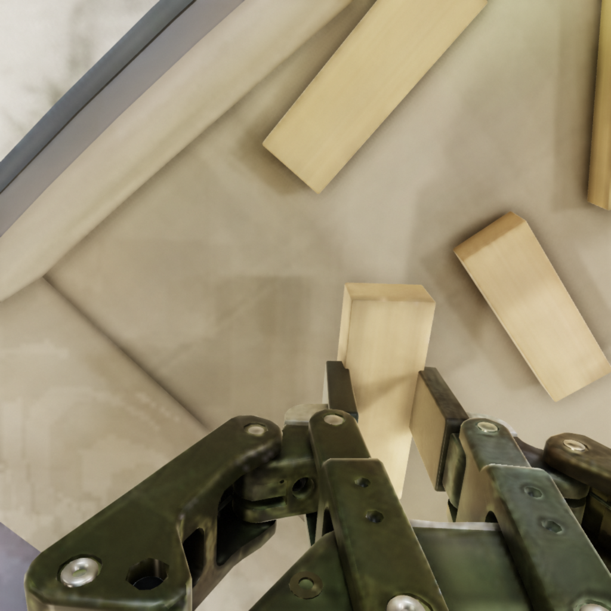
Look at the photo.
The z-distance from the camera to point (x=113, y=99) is 7.9 centimetres.
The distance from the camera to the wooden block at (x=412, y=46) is 15.7 centimetres.
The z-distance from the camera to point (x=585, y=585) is 7.2 centimetres.
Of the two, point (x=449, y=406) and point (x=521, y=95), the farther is point (x=521, y=95).
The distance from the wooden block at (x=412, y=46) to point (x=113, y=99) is 11.1 centimetres.
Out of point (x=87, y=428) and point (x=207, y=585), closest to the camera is point (x=207, y=585).
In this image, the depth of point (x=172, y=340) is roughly 21.5 centimetres.
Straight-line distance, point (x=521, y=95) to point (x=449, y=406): 11.3 centimetres.
